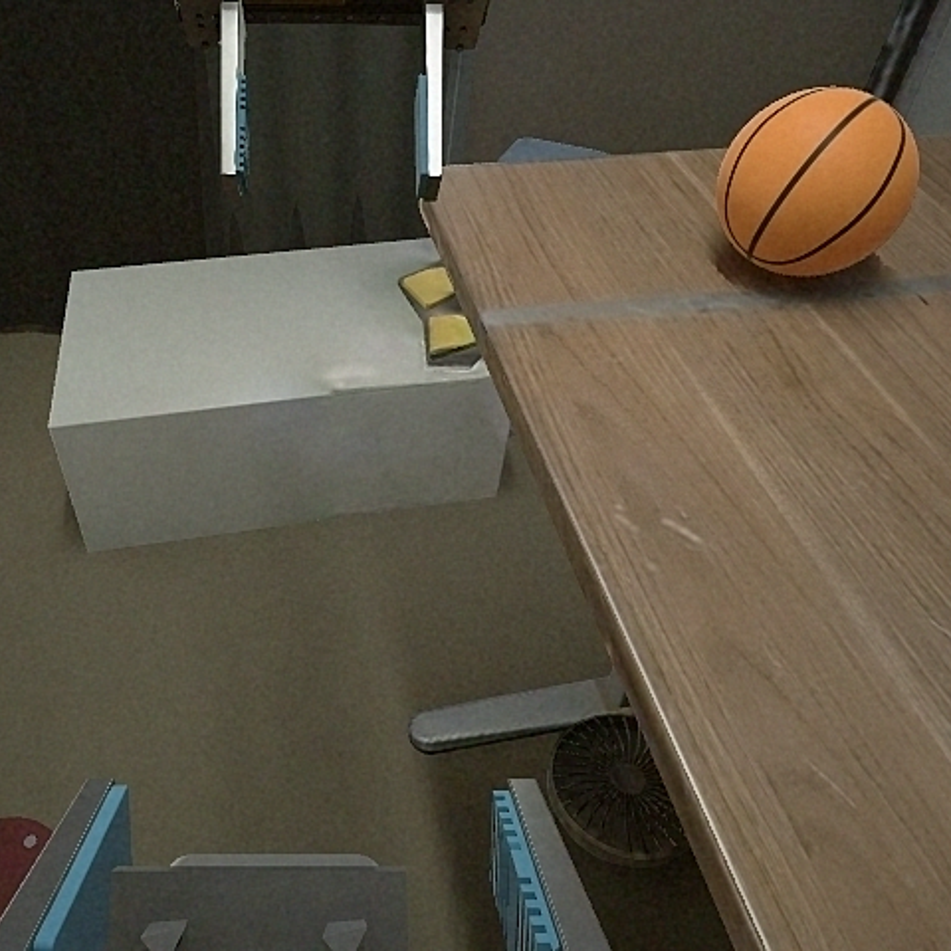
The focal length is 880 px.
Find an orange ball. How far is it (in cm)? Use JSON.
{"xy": [787, 197], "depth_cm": 55.5}
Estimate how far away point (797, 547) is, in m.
0.449
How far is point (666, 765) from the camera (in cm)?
37.9
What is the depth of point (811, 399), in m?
0.531
